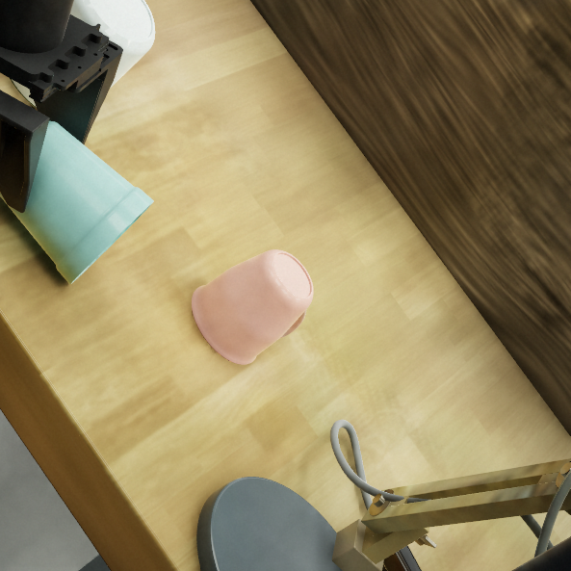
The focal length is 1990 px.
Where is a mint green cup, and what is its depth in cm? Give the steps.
Pixel: (83, 209)
Edges: (30, 233), (102, 160)
Apparent size = √((102 − 30)² + (233 − 160)²) = 103 px
True size ≈ 6.4 cm
Depth = focal length × true size / apparent size = 1990 × 6.4 / 103 = 123.7 cm
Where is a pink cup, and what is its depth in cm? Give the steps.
Pixel: (220, 309)
Edges: (204, 337), (307, 273)
Apparent size = √((307 − 204)² + (337 − 273)²) = 121 px
True size ≈ 8.2 cm
Depth = focal length × true size / apparent size = 1990 × 8.2 / 121 = 134.9 cm
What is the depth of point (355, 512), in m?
1.344
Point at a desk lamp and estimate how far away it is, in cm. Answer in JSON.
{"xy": [272, 531], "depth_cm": 124.2}
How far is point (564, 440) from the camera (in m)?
1.611
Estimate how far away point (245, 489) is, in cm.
124.8
